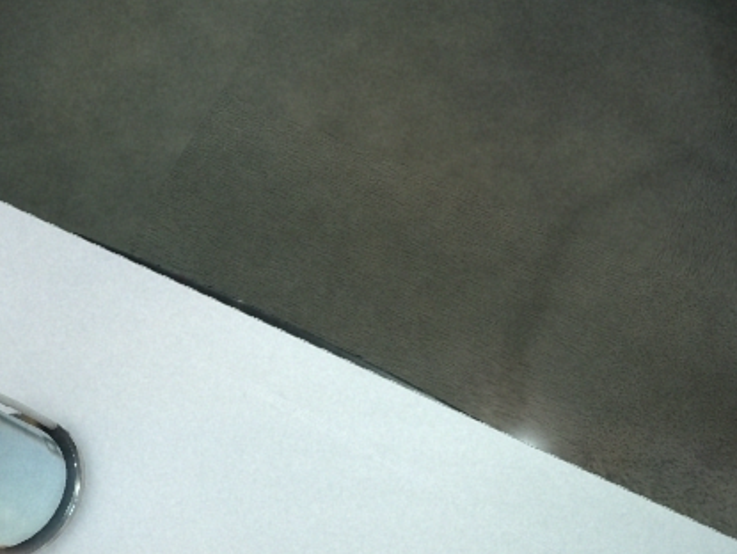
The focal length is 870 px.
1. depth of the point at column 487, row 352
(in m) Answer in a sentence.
It's 1.86 meters away.
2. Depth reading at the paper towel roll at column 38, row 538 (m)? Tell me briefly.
0.92 meters, roughly.
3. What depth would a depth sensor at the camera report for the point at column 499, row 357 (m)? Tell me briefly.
1.86 meters, roughly.
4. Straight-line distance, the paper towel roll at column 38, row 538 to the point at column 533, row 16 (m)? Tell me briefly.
About 1.73 meters apart.
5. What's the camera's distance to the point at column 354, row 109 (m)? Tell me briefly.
Somewhere near 2.10 meters.
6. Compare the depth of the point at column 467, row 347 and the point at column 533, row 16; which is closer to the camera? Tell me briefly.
Looks like the point at column 467, row 347.
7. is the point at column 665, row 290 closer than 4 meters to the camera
yep
